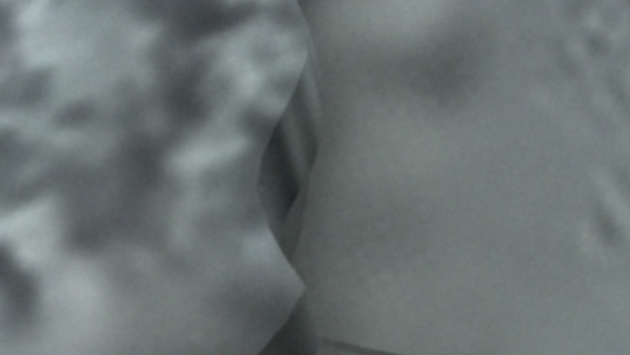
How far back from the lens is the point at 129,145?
Approximately 0.146 m.
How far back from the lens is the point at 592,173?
Approximately 0.147 m.
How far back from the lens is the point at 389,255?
Approximately 0.146 m.
